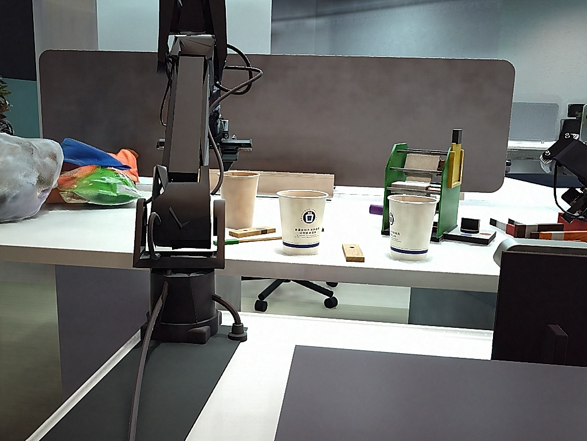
* **the chair located at x=260, y=304 distance to camera:** 271.7 cm
* **the white paper cup located at x=293, y=211 distance to camera:** 80.5 cm
* **point x=130, y=405 distance to camera:** 39.2 cm
* **the green rack located at x=413, y=179 distance to camera:** 100.4 cm
* **the green packet located at x=97, y=188 distance to camera:** 112.1 cm
* **point x=195, y=162 distance to camera:** 54.9 cm
* **closest between point x=125, y=396 and point x=203, y=186:** Point x=125, y=396
